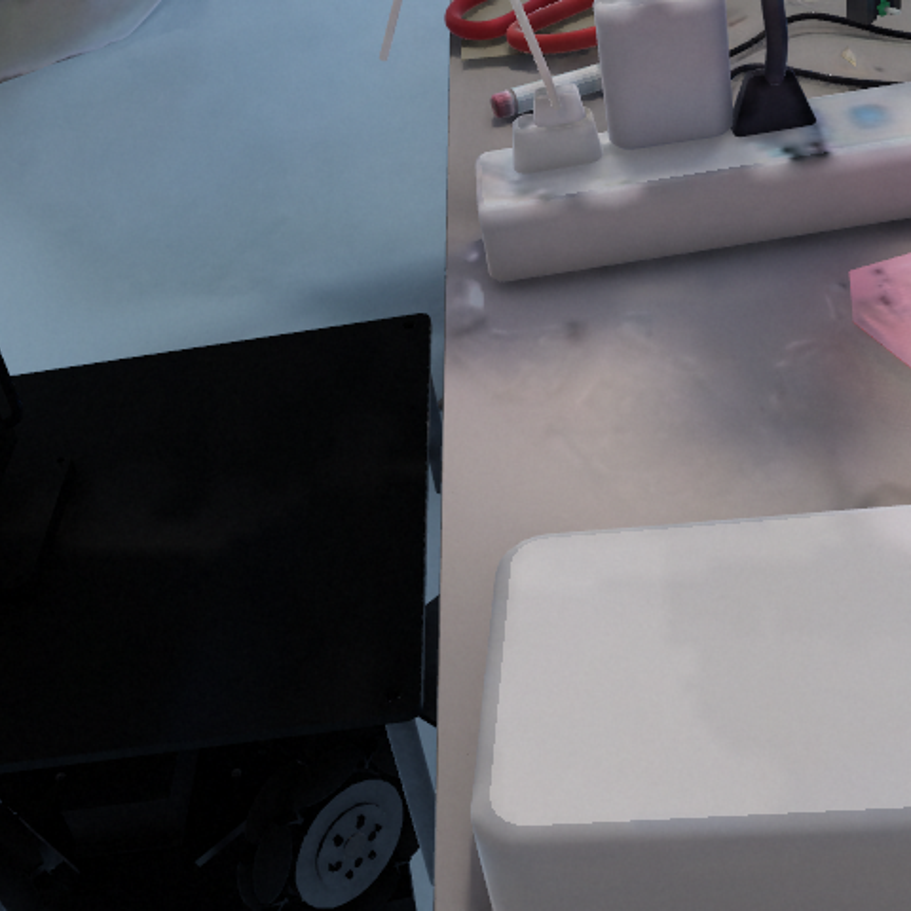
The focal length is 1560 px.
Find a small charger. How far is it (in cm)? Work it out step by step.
Position in the image: (572, 135)
Opposite edges: (512, 134), (593, 120)
Size in pixels = √((593 − 512)² + (134 − 120)²) = 82 px
Real size ≈ 3.1 cm
Depth = focal length × real size ÷ size in pixels = 1560 × 3.1 ÷ 82 = 59.0 cm
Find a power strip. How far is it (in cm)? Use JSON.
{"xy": [860, 177], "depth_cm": 56.7}
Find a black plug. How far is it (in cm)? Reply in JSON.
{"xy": [767, 105], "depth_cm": 58.0}
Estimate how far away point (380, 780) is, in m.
1.213
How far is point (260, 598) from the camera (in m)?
1.107
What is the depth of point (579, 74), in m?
0.715
